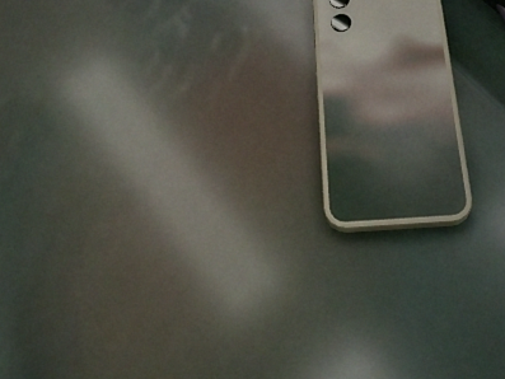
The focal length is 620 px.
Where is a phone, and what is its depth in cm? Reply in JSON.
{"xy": [379, 74], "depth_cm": 34.0}
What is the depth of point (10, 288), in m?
0.325
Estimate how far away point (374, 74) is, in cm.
34.0
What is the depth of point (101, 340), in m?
0.309
